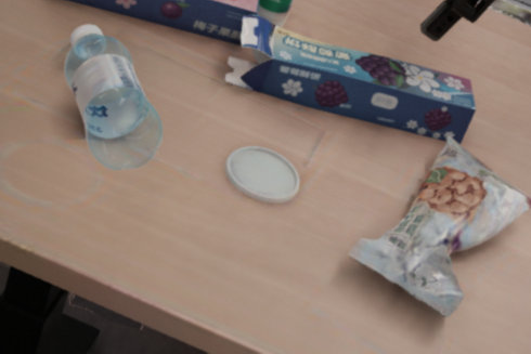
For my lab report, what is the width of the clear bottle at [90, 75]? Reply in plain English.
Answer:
Approximately 6 cm.
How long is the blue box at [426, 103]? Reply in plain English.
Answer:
23 cm, roughly.
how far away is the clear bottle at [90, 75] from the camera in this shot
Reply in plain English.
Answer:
It's 122 cm away.
